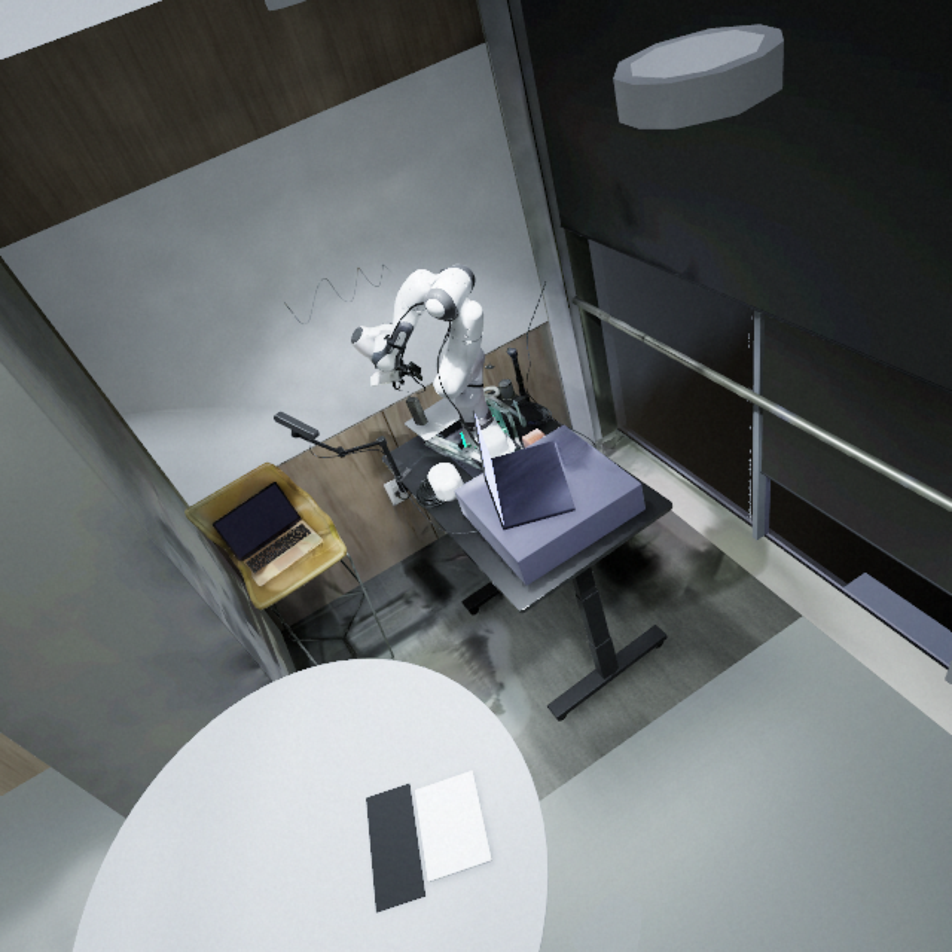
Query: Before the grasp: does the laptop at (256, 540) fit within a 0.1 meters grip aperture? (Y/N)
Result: N
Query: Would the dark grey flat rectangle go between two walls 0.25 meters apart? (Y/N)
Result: Y
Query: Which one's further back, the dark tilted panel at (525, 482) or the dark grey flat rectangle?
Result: the dark tilted panel
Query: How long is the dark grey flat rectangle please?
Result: 0.25 meters
